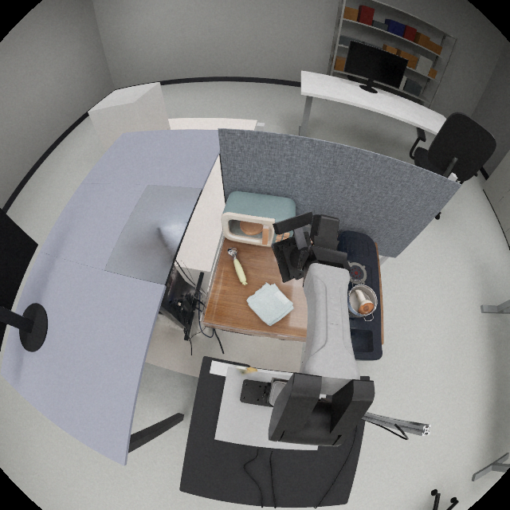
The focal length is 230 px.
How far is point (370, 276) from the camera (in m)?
0.714
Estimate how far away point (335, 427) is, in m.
0.190
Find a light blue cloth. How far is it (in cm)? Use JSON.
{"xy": [263, 304], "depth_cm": 69.7}
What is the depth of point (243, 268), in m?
0.766
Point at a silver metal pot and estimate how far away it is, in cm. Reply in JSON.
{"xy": [352, 301], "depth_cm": 66.1}
